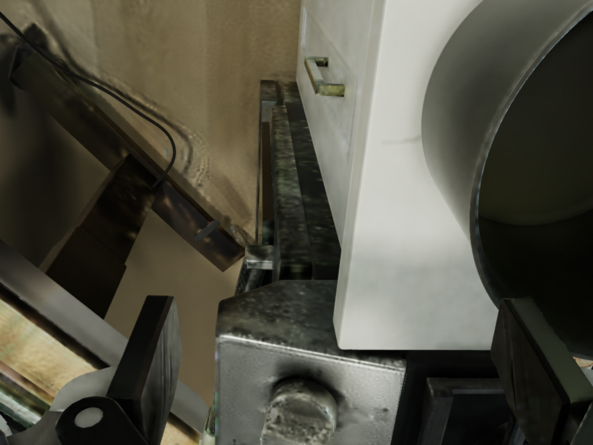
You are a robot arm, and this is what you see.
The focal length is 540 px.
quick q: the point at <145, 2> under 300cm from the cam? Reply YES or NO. YES
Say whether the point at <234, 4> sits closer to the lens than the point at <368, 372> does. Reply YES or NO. NO
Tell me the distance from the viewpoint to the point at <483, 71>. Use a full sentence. From the lens, the point at <483, 71> is about 21.3cm away.
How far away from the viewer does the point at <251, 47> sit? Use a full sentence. The point at <251, 47> sits 114.9cm from the camera.
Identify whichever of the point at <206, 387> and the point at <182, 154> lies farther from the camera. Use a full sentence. When the point at <206, 387> and the point at <182, 154> are compared by camera distance, the farther is the point at <206, 387>.
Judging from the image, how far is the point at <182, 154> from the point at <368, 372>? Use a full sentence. Measured in 3D, the distance from the point at <182, 154> to the point at <368, 372> is 96.8cm.
